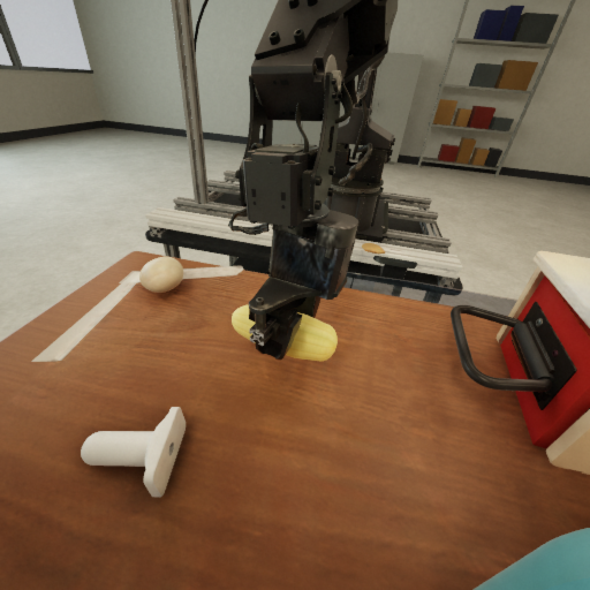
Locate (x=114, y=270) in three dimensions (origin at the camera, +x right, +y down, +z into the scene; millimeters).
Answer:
(-222, -31, 372)

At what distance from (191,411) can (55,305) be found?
20.4 cm

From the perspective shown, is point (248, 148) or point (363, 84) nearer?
point (248, 148)

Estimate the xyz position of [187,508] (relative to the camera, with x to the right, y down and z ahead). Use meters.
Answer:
(-0.062, 0.124, 0.175)

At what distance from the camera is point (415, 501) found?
187 mm

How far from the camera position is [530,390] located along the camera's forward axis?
213mm

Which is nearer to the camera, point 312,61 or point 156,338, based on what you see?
point 312,61

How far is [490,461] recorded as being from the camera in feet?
0.69

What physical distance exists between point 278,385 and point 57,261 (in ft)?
6.05

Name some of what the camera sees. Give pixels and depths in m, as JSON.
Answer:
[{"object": "white drawer cabinet", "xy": [559, 266], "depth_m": 0.241}, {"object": "red-fronted drawer", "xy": [556, 353], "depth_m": 0.219}, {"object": "beige potato", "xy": [154, 270], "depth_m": 0.324}]

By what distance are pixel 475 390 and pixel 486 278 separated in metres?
1.80

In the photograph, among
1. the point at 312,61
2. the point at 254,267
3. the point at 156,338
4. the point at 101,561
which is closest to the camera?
the point at 312,61

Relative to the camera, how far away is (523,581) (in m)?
0.08

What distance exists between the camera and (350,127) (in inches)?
16.10

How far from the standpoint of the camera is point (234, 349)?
27.9 cm

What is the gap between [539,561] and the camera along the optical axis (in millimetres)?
77

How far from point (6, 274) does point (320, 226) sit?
6.272ft

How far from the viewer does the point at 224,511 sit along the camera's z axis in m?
0.18
